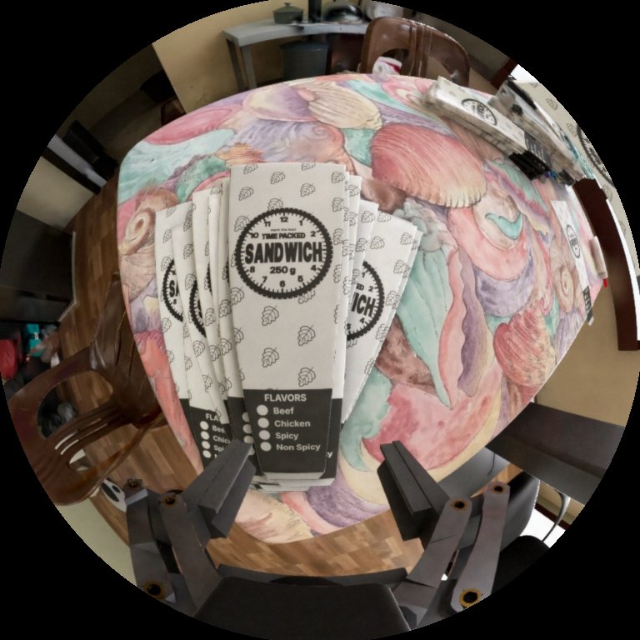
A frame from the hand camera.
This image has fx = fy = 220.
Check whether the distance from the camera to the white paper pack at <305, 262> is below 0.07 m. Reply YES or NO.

NO

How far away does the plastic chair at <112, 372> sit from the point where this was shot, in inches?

Approximately 16.4 in.

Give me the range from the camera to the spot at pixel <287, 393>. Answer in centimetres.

About 16.7 cm from the camera.

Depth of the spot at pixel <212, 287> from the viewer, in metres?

Somewhere near 0.177 m.

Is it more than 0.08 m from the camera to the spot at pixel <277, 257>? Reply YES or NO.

YES

